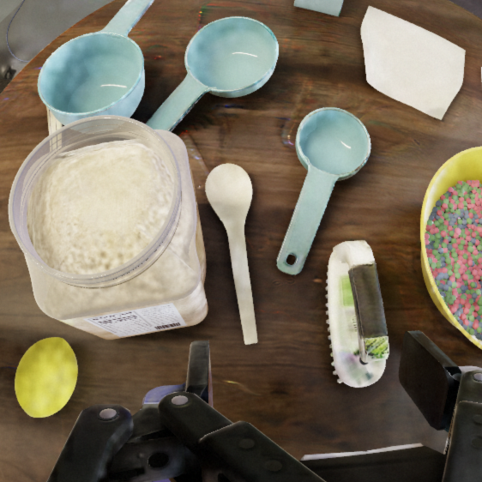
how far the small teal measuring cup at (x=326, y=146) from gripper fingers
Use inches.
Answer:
roughly 10.1 in
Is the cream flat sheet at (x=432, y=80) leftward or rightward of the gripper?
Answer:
right
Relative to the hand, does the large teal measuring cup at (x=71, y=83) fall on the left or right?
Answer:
left
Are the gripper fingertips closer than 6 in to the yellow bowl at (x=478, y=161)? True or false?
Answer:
false
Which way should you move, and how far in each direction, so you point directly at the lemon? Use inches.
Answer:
left by 6.3 in, down by 2.8 in
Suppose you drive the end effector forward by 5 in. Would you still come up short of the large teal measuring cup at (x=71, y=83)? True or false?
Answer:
true
